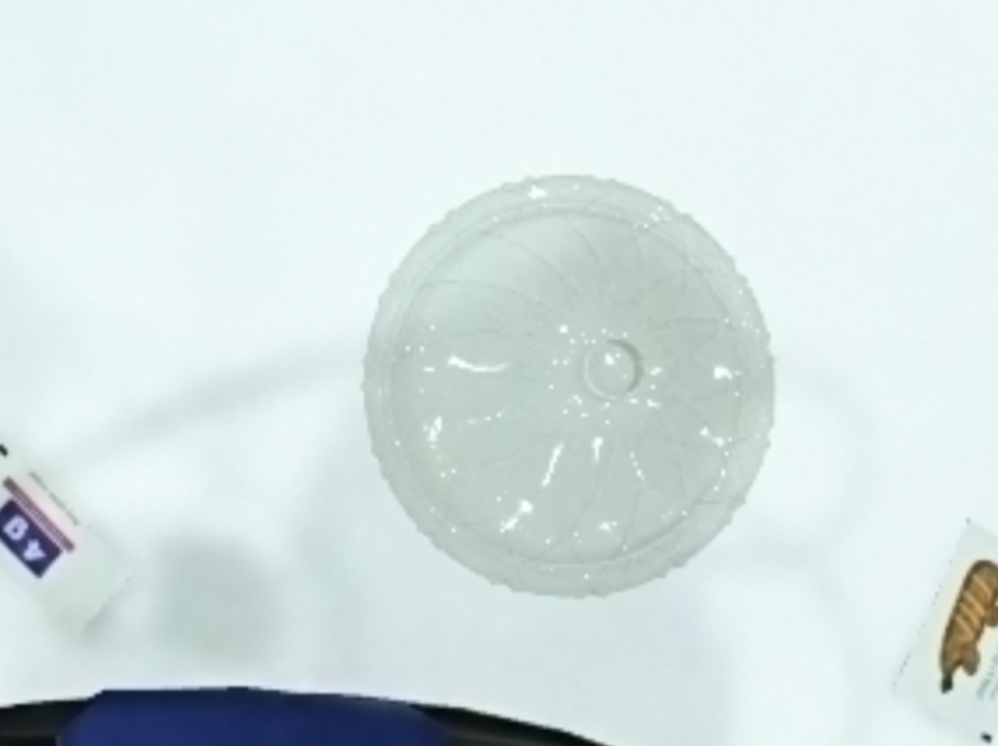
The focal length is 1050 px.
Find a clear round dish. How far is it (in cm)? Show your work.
Location: (527, 341)
Opposite edges: (569, 175), (569, 598)
Apparent size = 598 − 175 = 423 px
Real size ≈ 12.0 cm
Depth = focal length × real size / apparent size = 1050 × 12.0 / 423 = 29.8 cm
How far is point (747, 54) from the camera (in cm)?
32.1
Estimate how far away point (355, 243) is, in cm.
31.0
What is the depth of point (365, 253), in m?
0.309
